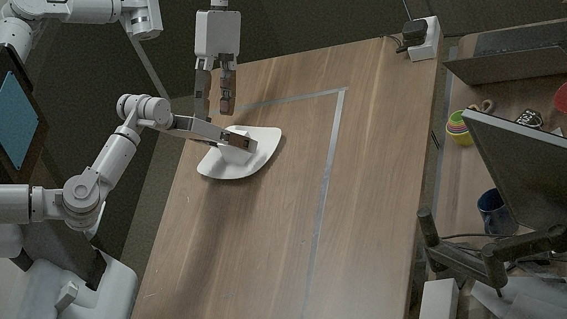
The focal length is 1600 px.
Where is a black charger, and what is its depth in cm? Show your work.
Location: (416, 32)
Edge pixels: (402, 32), (427, 27)
Apparent size = sqrt((427 - 402)^2 + (32 - 27)^2) = 25 px
Physical size: about 7.3 cm
Depth = focal length * physical size / apparent size = 1600 * 7.3 / 25 = 467.2 cm
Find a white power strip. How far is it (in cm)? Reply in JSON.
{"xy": [433, 36], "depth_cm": 443.4}
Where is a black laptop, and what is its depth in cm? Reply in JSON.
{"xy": [507, 53], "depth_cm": 410.8}
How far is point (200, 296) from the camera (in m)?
4.010
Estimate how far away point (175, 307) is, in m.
4.014
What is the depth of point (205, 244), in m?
4.162
